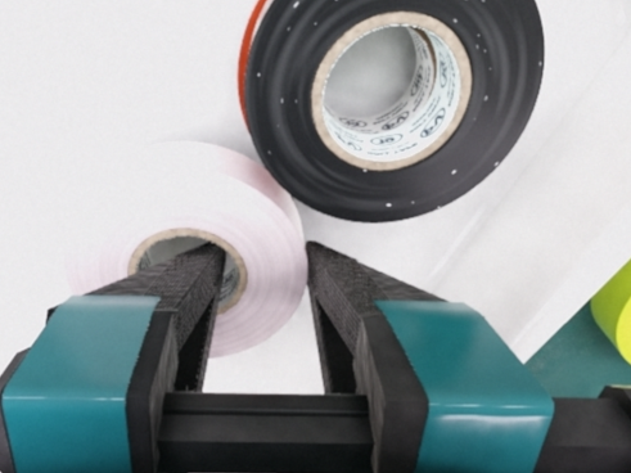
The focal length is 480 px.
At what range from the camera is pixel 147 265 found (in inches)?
6.17

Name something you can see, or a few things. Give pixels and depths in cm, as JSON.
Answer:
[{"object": "black tape", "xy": [496, 61], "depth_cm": 11.3}]

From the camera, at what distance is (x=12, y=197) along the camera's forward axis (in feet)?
0.538

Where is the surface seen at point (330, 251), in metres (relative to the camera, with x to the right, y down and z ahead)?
(0.004, 0.005, 0.148)

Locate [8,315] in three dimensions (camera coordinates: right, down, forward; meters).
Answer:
(-0.134, 0.034, 0.194)

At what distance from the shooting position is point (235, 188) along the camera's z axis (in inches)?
5.18

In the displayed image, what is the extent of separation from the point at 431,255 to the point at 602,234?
0.059 m

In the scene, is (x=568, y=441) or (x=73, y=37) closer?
(x=568, y=441)

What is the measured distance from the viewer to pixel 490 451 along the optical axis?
78 mm

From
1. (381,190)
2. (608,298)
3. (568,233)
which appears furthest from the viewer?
(608,298)

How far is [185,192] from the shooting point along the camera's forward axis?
0.427ft

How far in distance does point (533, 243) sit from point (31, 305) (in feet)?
0.642

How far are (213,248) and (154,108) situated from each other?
0.165ft

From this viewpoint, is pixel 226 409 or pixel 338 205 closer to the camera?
pixel 226 409

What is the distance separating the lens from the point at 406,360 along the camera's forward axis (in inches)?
3.26

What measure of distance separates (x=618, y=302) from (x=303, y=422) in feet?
0.527

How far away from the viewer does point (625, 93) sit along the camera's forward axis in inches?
5.70

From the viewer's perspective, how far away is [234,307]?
15.6 cm
